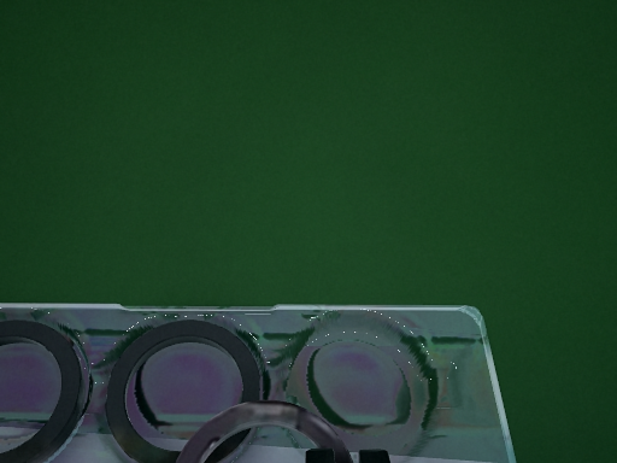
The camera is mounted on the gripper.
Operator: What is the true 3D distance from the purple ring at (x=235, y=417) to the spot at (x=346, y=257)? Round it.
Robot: Best guess: 11 cm.
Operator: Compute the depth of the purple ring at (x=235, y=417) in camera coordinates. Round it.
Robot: 18 cm or so.
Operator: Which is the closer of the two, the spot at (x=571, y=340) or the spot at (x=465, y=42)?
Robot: The spot at (x=571, y=340), I think.
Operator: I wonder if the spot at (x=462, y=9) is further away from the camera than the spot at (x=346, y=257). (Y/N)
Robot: Y
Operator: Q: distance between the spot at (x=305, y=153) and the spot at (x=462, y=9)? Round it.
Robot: Around 17 cm.
